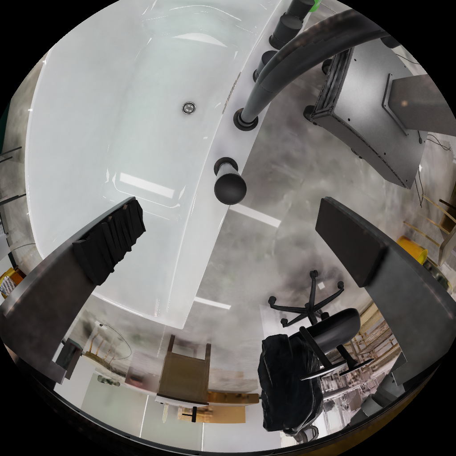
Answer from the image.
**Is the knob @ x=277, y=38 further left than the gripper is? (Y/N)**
N

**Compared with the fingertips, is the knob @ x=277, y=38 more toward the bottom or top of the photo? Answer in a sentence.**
The knob @ x=277, y=38 is closer to the top edge than the fingertips.

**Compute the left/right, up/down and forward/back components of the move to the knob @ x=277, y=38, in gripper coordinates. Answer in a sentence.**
In the end effector's own frame, reaching the knob @ x=277, y=38 takes a move of 85 mm to the right, 260 mm up and 227 mm forward.

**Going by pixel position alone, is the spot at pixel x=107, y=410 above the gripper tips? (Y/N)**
N.

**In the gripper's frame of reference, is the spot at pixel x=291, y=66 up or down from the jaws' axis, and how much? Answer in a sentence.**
For the arm to point straight at the spot at pixel x=291, y=66, its up/down shift in the end effector's frame is 90 mm up.

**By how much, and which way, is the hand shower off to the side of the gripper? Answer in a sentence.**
Compared with the fingertips, the hand shower sits off to the side by 4 mm to the left.

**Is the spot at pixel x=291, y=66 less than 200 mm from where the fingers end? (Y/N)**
Y

